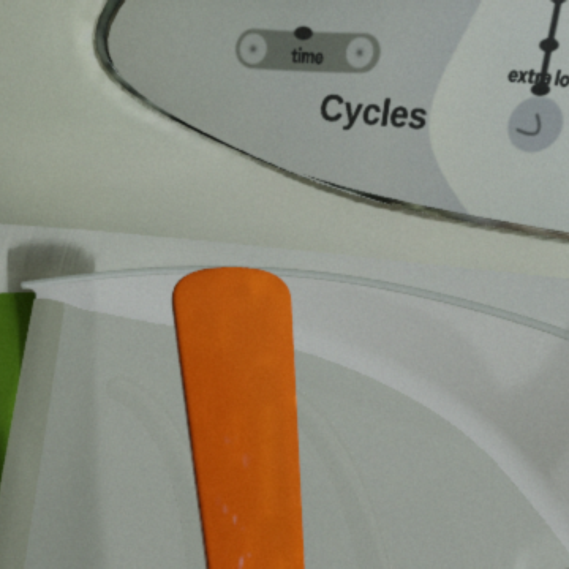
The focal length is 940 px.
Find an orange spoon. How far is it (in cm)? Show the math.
Position in the image: (252, 326)
Edges: (186, 421), (296, 416)
Span in the image = sqrt((296 - 186)^2 + (421 - 416)^2) = 110 px
Real span ≈ 2.0 cm
Depth = focal length * real span / span in the image = 940 * 2.0 / 110 = 17.1 cm
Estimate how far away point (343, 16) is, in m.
0.248
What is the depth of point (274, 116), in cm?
26.2
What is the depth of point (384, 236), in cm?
28.8
